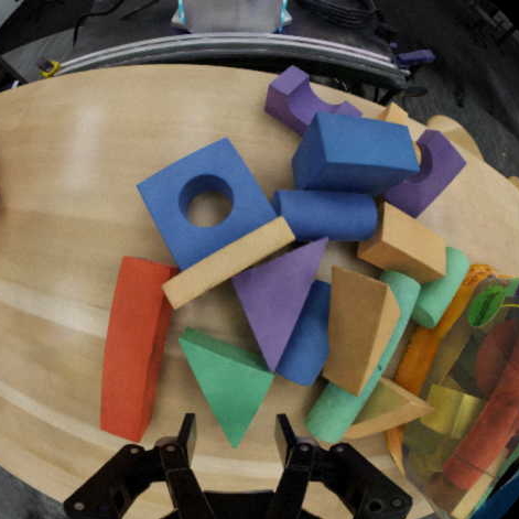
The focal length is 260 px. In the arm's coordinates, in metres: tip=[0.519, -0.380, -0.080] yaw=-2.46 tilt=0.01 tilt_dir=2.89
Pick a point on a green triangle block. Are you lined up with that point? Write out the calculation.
Green triangle block: pixel (216, 369)
Spot straight below the gripper: (235, 413)
Offset right in the picture: about -0.014 m
Offset up in the picture: about 0.037 m
Picture right, in the arm's axes = (cos(yaw), sin(yaw)) = (cos(-2.46), sin(-2.46)) = (-0.777, -0.630)
Picture up, in the arm's axes = (-sin(yaw), cos(yaw)) = (0.630, -0.777)
Move = offset right * picture right + offset up * picture up = -0.014 * (-0.777, -0.630) + 0.037 * (0.630, -0.777) = (0.034, -0.020) m
Goal = tip + move = (0.519, -0.380) + (0.034, -0.020) = (0.553, -0.400) m
Length of the move = sqrt(0.034^2 + (-0.020)^2) = 0.039 m
Lined up (within 0.02 m)? 0.039 >= 0.02, so no
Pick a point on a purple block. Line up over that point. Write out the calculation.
Purple block: pixel (268, 283)
Spot straight below the gripper: (235, 413)
Offset right in the picture: about 0.021 m
Offset up in the picture: about 0.096 m
Picture right, in the arm's axes = (cos(yaw), sin(yaw)) = (cos(-2.46), sin(-2.46)) = (-0.777, -0.630)
Picture up, in the arm's axes = (-sin(yaw), cos(yaw)) = (0.630, -0.777)
Move = offset right * picture right + offset up * picture up = 0.021 * (-0.777, -0.630) + 0.096 * (0.630, -0.777) = (0.044, -0.088) m
Goal = tip + move = (0.519, -0.380) + (0.044, -0.088) = (0.563, -0.468) m
Length of the move = sqrt(0.044^2 + (-0.088)^2) = 0.098 m
Lined up before the move (within 0.02 m)? 0.098 >= 0.02, so no
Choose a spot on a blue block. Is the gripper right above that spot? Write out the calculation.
Blue block: pixel (219, 171)
Spot straight below the gripper: (235, 413)
Offset right in the picture: about -0.012 m
Offset up in the picture: about 0.174 m
Picture right, in the arm's axes = (cos(yaw), sin(yaw)) = (cos(-2.46), sin(-2.46)) = (-0.777, -0.630)
Picture up, in the arm's axes = (-sin(yaw), cos(yaw)) = (0.630, -0.777)
Move = offset right * picture right + offset up * picture up = -0.012 * (-0.777, -0.630) + 0.174 * (0.630, -0.777) = (0.119, -0.128) m
Goal = tip + move = (0.519, -0.380) + (0.119, -0.128) = (0.638, -0.508) m
Length of the move = sqrt(0.119^2 + (-0.128)^2) = 0.175 m
Lined up (within 0.02 m)? 0.175 >= 0.02, so no
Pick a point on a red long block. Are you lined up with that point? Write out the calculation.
Red long block: pixel (139, 293)
Spot straight below the gripper: (235, 413)
Offset right in the picture: about -0.066 m
Offset up in the picture: about 0.090 m
Picture right, in the arm's axes = (cos(yaw), sin(yaw)) = (cos(-2.46), sin(-2.46)) = (-0.777, -0.630)
Picture up, in the arm's axes = (-sin(yaw), cos(yaw)) = (0.630, -0.777)
Move = offset right * picture right + offset up * picture up = -0.066 * (-0.777, -0.630) + 0.090 * (0.630, -0.777) = (0.108, -0.028) m
Goal = tip + move = (0.519, -0.380) + (0.108, -0.028) = (0.627, -0.408) m
Length of the move = sqrt(0.108^2 + (-0.028)^2) = 0.112 m
Lined up (within 0.02 m)? 0.112 >= 0.02, so no
